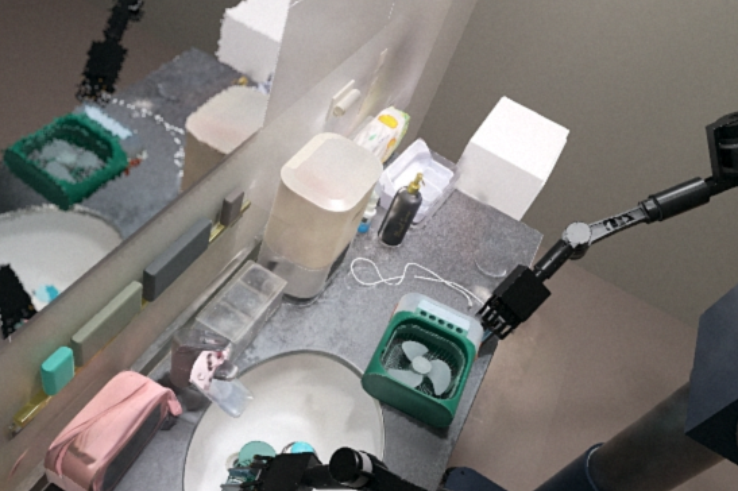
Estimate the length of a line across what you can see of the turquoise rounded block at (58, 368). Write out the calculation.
True size ≈ 5.7 cm
Opposite edges: (43, 385), (72, 355)
Size in pixels = sqrt((72 - 43)^2 + (385 - 355)^2) = 42 px
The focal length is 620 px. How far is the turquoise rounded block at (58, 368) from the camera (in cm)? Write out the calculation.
Depth = focal length * true size / size in pixels = 620 * 5.7 / 42 = 84.1 cm
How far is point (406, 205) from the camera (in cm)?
153.0
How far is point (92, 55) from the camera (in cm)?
60.7
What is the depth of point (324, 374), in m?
1.445
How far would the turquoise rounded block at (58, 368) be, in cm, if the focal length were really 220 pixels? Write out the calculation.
Depth = focal length * true size / size in pixels = 220 * 5.7 / 42 = 29.9 cm
